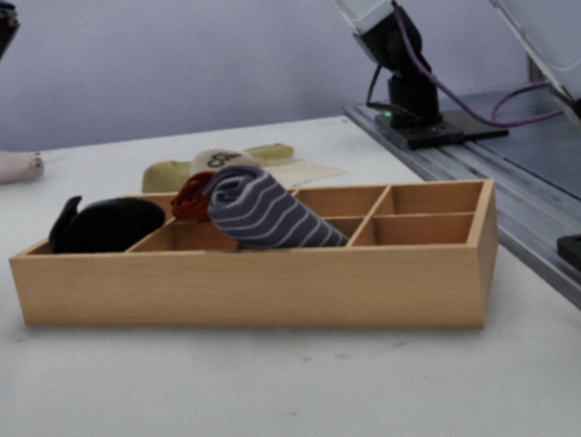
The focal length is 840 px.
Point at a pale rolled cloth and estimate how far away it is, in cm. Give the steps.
Location: (3, 163)
Opposite edges: (6, 152), (10, 184)
Apparent size = √((10 − 6)² + (184 − 152)²) = 32 px
Physical size ≈ 4.0 cm
Distance from the camera = focal length × physical size / apparent size = 840 × 4.0 / 32 = 105.0 cm
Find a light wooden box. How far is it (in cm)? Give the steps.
Location: (417, 238)
Opposite edges: (12, 274), (496, 253)
Apparent size = √((496 − 12)² + (274 − 253)²) = 484 px
Physical size ≈ 31.6 cm
Distance from the camera = focal length × physical size / apparent size = 840 × 31.6 / 484 = 54.8 cm
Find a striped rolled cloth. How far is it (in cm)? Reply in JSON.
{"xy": [241, 216], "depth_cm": 50.8}
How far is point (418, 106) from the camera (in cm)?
104.4
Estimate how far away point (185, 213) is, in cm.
58.2
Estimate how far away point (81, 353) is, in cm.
52.0
